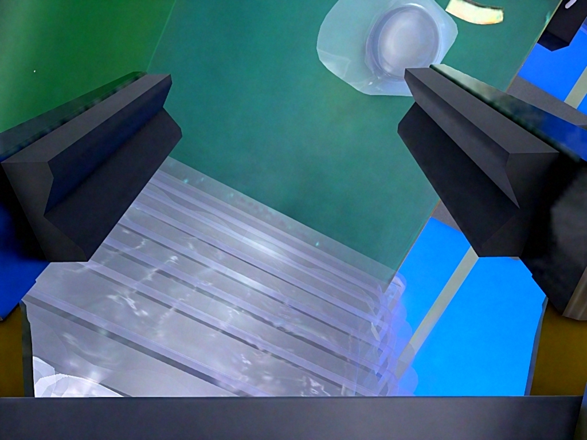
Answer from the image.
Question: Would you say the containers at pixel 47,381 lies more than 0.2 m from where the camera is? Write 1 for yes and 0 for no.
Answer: 0

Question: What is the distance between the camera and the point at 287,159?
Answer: 0.347 m

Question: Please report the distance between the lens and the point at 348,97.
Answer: 0.335 m

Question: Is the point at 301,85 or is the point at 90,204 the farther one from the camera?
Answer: the point at 301,85

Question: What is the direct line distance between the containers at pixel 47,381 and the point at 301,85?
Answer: 0.281 m

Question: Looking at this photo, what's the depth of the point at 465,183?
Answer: 0.078 m

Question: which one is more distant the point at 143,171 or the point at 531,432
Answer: the point at 143,171

